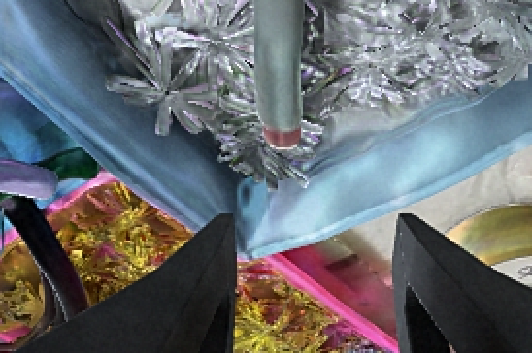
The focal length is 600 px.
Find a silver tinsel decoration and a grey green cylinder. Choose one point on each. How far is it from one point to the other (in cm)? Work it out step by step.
Silver tinsel decoration: at (354, 32), depth ≈ 15.2 cm
Grey green cylinder: at (282, 84), depth ≈ 14.6 cm
Offset in the image plane ≈ 2.4 cm
Depth offset = 15.2 - 14.6 = 0.6 cm
Straight-line distance = sqrt(offset in the image plane^2 + depth offset^2) = sqrt(2.4^2 + 0.6^2) = 2.5 cm
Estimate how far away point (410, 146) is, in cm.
17.8
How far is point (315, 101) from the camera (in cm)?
17.4
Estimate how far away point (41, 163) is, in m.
0.17
